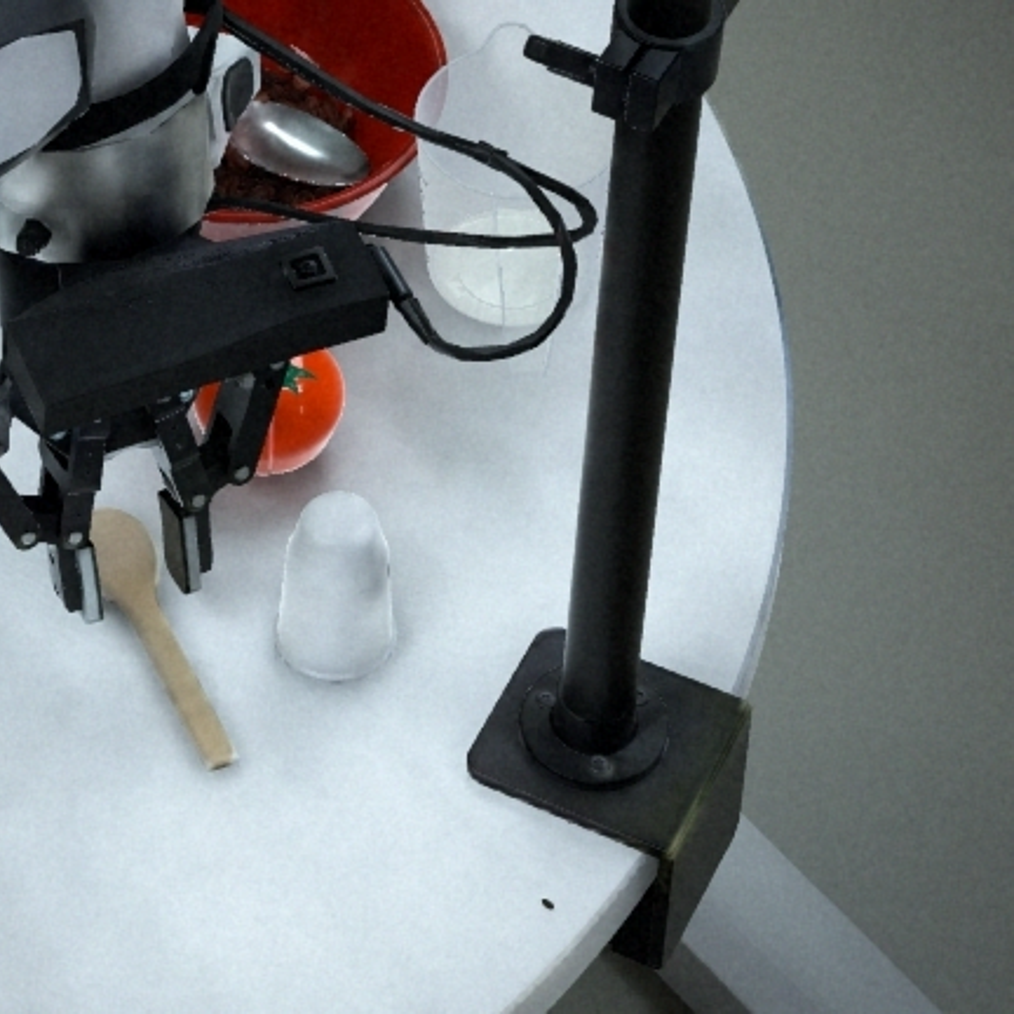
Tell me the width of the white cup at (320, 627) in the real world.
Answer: 0.04 meters
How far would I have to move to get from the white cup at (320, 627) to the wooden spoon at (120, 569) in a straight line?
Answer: 0.09 meters
